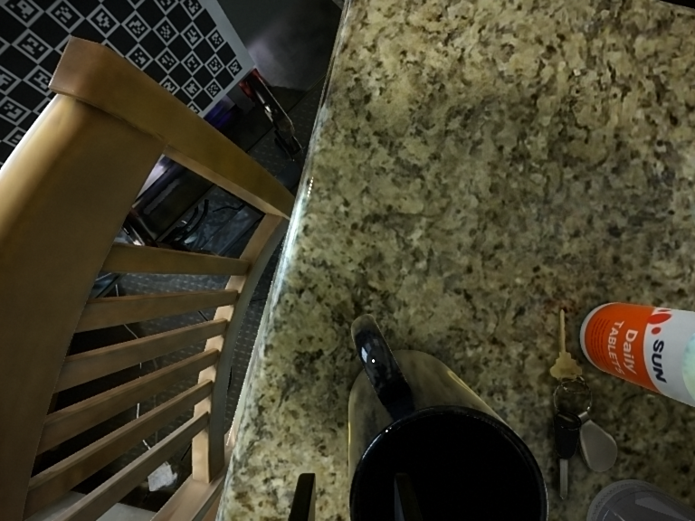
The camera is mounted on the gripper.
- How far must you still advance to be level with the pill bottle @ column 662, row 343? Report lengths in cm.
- 3.0 centimetres
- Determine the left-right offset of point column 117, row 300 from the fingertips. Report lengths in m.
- left by 0.185 metres
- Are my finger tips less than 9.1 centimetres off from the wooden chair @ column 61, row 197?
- no
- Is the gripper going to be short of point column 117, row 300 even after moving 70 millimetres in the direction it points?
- yes
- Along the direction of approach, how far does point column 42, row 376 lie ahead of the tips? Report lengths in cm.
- 6.9 centimetres
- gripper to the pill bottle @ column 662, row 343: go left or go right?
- right
